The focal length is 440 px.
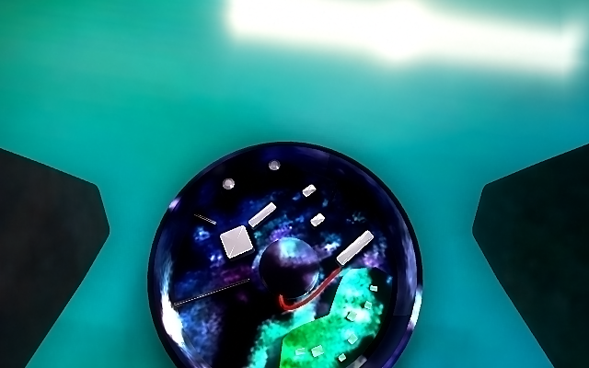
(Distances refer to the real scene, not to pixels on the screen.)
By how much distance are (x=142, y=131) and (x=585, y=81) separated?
0.126 meters

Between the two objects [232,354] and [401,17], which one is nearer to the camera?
[232,354]

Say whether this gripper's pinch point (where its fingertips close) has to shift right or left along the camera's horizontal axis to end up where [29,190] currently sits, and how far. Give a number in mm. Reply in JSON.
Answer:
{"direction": "left", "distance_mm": 37}

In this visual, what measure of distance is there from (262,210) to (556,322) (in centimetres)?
6.1

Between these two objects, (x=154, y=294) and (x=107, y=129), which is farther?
(x=107, y=129)

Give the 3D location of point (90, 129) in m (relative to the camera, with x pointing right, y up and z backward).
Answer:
(-0.056, 0.015, -0.120)

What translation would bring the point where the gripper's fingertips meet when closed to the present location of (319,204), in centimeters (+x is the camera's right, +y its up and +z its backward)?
(0.7, 0.0, -1.8)

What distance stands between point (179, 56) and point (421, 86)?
0.232 feet

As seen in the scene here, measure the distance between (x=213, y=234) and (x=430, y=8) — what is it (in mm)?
95

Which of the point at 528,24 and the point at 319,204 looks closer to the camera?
the point at 319,204

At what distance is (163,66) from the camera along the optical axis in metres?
0.127

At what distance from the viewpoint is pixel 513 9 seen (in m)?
0.134

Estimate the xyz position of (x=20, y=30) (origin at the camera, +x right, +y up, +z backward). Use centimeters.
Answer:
(-8.2, 4.6, -13.1)

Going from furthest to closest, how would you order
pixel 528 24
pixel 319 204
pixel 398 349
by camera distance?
pixel 528 24 > pixel 319 204 > pixel 398 349

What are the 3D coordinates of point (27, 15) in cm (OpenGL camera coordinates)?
(-8.2, 5.2, -13.3)

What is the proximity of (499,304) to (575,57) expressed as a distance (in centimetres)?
7.8

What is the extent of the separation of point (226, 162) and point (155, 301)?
3.3cm

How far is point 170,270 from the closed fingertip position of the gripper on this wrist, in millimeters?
33

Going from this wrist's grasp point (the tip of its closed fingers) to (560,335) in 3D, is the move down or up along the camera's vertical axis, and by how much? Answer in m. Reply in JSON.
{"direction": "down", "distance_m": 0.017}

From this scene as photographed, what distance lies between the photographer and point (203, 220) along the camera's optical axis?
4.02 inches

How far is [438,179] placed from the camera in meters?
0.114

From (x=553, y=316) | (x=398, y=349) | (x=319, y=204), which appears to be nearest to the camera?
(x=553, y=316)

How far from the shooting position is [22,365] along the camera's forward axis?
6.2cm

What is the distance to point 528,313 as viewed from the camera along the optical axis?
69mm

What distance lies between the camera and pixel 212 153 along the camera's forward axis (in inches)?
4.61

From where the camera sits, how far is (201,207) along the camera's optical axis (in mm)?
104

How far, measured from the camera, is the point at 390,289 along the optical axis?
94 millimetres
